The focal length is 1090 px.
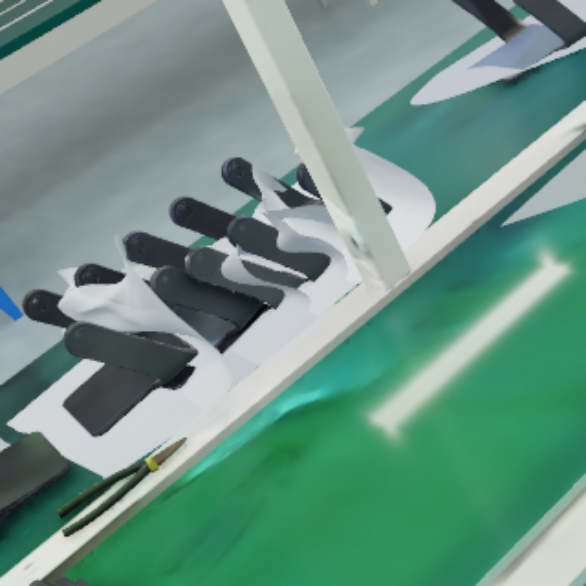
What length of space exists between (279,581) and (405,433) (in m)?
0.181

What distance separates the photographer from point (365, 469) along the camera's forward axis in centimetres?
96.1

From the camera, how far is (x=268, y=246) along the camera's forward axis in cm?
121.0

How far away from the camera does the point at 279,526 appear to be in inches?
37.40

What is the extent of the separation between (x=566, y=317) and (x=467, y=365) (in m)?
0.103

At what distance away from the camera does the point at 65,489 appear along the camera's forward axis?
115.2 centimetres

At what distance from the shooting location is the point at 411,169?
1447 mm

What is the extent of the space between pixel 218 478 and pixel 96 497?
141 millimetres

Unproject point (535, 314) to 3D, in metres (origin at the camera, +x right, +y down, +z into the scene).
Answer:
(0.234, 0.020, 1.044)

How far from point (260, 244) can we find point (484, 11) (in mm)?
660

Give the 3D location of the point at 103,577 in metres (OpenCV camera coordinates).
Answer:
(-0.173, 0.261, 1.006)

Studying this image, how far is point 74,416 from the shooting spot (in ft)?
4.136

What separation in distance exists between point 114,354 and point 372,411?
298mm

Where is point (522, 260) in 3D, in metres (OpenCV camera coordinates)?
(0.242, -0.034, 1.139)

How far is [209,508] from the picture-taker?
102.2 cm

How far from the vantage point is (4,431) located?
1337 millimetres

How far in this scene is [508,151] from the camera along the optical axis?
4.454 ft
